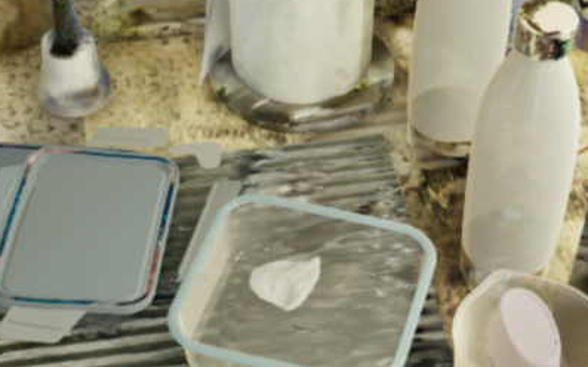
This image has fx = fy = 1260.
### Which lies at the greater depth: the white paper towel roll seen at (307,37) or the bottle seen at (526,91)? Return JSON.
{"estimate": "white paper towel roll"}

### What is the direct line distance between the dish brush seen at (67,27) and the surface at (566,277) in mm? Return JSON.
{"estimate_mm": 512}

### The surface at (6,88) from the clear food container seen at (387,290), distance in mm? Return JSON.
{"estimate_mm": 460}

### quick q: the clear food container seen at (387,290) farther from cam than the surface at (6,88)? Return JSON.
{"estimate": false}

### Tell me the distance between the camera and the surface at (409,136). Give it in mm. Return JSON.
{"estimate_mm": 1200}

